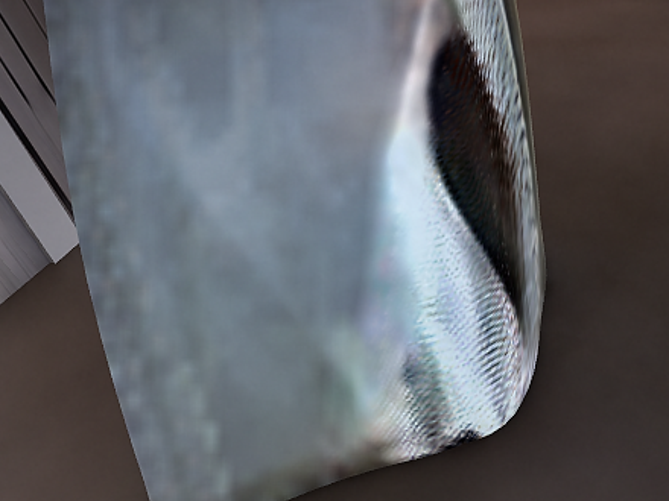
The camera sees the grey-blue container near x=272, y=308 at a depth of twenty-four inches.
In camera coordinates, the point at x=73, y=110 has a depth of twenty-three inches.
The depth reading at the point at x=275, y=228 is twenty-four inches.
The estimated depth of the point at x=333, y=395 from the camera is twenty-five inches.
